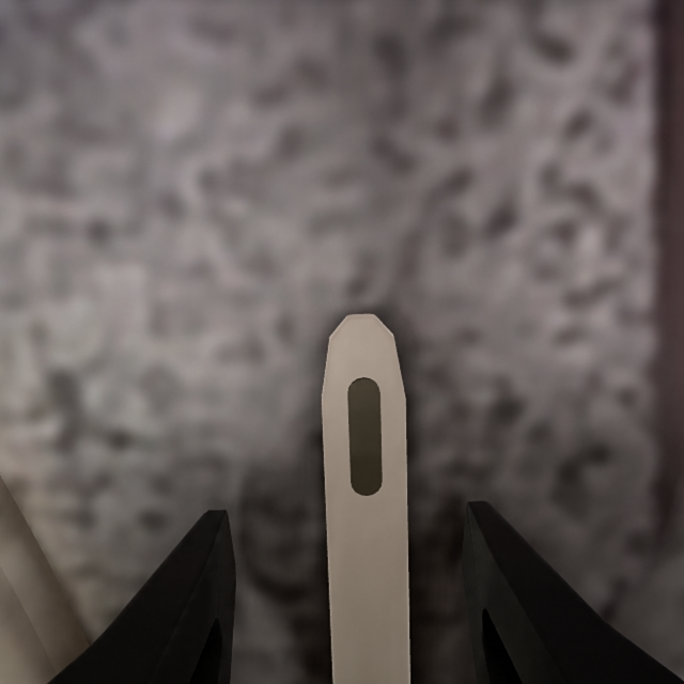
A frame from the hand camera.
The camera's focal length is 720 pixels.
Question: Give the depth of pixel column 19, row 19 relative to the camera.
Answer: 3.7 inches or so.

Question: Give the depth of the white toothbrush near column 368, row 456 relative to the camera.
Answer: 4.1 inches or so.

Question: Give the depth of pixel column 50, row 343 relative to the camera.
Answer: 4.2 inches or so.

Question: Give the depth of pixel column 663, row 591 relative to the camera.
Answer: 4.8 inches or so.

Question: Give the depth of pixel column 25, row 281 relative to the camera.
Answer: 4.1 inches or so.

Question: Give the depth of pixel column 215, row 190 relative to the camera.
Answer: 4.0 inches or so.

